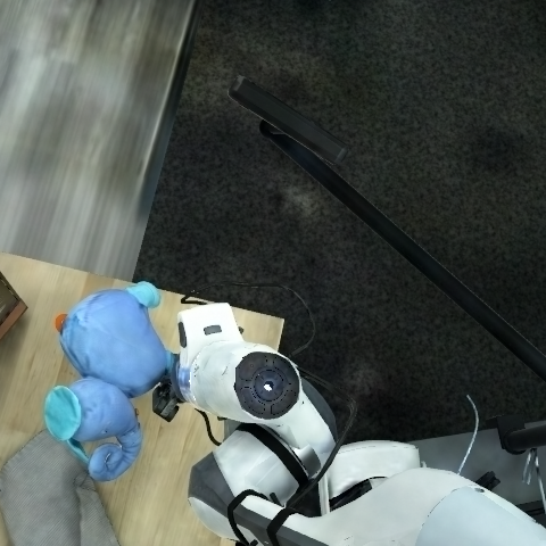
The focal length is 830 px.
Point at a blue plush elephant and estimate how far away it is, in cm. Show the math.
Position in the image: (117, 333)
Edge pixels: (97, 481), (121, 289)
Size in pixels = sqrt((121 - 97)^2 + (481 - 289)^2) = 193 px
Actual size: about 25.8 cm
Depth = focal length * actual size / size in pixels = 830 * 25.8 / 193 = 111.0 cm
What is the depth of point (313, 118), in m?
2.389
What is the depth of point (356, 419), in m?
2.174
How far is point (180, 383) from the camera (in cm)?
98.3
